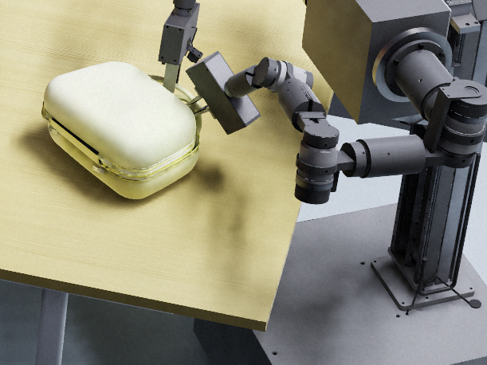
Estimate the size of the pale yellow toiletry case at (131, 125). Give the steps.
Real size ≈ 32.1 cm
Edge pixels: (66, 73), (189, 171)
Apparent size = √((189 − 66)² + (171 − 73)²) = 157 px
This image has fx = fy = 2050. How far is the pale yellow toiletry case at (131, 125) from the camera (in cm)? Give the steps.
Distance from the camera = focal length × real size / apparent size = 2050 × 32.1 / 157 = 419.1 cm
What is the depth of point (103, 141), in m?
4.039
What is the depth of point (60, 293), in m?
3.942
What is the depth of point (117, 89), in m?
4.139
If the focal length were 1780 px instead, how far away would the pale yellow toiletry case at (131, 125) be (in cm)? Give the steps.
Distance from the camera = focal length × real size / apparent size = 1780 × 32.1 / 157 = 363.9 cm
